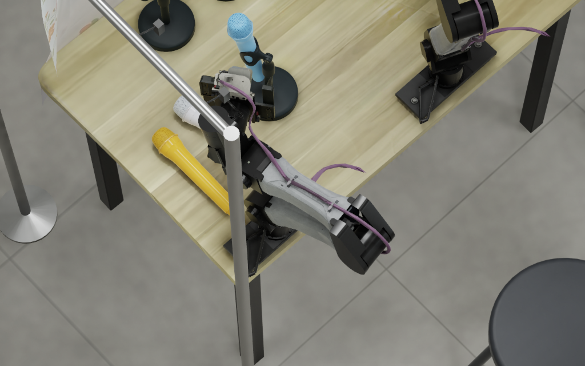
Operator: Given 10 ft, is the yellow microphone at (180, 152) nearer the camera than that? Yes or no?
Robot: no
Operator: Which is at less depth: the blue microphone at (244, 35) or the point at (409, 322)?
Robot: the blue microphone at (244, 35)
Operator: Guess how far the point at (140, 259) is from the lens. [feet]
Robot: roughly 17.2 ft
